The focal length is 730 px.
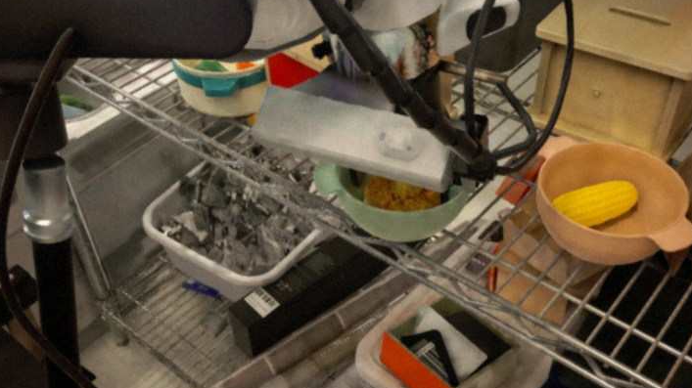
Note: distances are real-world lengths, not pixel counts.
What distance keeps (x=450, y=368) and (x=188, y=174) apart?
2.305 feet

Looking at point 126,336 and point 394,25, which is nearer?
point 394,25

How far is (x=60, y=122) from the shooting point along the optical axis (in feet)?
0.936

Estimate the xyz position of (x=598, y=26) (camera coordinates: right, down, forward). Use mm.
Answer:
(237, -157, 684)

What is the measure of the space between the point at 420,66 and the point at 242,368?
82.3cm

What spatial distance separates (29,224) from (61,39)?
0.092 metres

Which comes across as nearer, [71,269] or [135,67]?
[71,269]

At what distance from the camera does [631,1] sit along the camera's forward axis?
2.359ft

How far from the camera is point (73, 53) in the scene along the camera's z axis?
0.817ft

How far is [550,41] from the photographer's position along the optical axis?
0.693 meters

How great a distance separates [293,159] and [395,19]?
1.076m

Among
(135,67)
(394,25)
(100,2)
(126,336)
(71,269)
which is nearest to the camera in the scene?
(100,2)

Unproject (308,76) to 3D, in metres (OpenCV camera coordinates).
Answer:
(-0.035, -0.110, 0.683)

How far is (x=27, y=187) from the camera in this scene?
28.6 centimetres

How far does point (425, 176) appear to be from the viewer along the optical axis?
440 millimetres

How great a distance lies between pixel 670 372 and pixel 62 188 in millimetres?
439

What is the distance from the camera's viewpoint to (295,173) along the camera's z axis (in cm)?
142.5

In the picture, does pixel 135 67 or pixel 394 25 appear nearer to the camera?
pixel 394 25

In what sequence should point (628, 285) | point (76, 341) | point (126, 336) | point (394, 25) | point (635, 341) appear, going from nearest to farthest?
point (76, 341)
point (394, 25)
point (628, 285)
point (635, 341)
point (126, 336)

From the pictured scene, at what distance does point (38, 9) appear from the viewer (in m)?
0.241

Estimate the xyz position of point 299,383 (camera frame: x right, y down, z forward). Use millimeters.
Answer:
(-76, 307, 1180)

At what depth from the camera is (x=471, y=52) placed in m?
0.397
